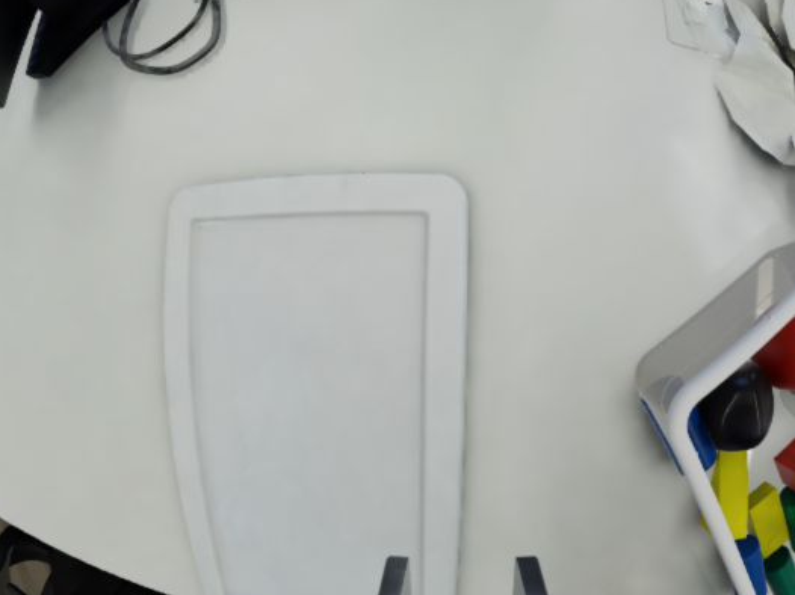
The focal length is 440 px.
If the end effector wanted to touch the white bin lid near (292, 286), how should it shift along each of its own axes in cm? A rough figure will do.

Left 10 centimetres, then up 10 centimetres, then forward 12 centimetres.

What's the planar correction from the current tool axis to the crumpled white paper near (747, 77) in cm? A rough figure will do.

Right 21 centimetres, then up 26 centimetres.

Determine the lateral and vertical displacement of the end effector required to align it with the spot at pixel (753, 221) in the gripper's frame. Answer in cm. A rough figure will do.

Right 21 centimetres, then up 15 centimetres.

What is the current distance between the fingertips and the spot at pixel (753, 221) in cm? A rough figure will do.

29 centimetres.

